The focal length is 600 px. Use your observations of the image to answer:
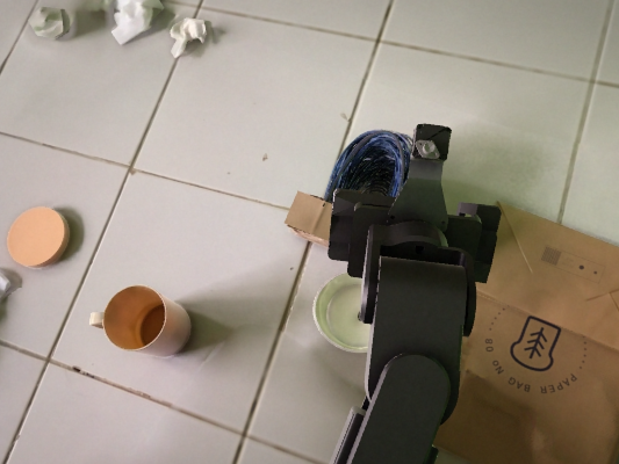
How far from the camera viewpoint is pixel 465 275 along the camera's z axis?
0.400 meters

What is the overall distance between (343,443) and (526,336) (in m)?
0.449

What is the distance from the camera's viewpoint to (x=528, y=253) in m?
0.777

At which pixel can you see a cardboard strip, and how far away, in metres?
(318, 225), 0.743 metres

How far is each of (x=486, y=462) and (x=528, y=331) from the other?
0.548 feet

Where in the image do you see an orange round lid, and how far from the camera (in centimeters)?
(43,241), 87.7 centimeters

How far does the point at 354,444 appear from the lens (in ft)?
1.196

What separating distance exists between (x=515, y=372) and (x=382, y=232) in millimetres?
388

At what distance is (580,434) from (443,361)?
42.7cm

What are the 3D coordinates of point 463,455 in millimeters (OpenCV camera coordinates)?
(185, 267, 718)

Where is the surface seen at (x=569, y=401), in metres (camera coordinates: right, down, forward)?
(0.310, 0.203, 0.717)

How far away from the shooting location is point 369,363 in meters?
0.385

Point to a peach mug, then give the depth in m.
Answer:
[136, 323], 0.813 m

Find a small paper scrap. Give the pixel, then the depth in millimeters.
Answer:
(187,27), 955 millimeters

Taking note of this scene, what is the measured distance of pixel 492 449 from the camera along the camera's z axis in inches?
28.14

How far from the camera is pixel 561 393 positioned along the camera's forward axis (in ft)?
2.367

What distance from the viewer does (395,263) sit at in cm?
40.6

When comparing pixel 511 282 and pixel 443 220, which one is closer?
pixel 443 220

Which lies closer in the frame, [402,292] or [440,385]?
[440,385]

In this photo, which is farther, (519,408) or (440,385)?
(519,408)

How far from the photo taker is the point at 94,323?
742 mm
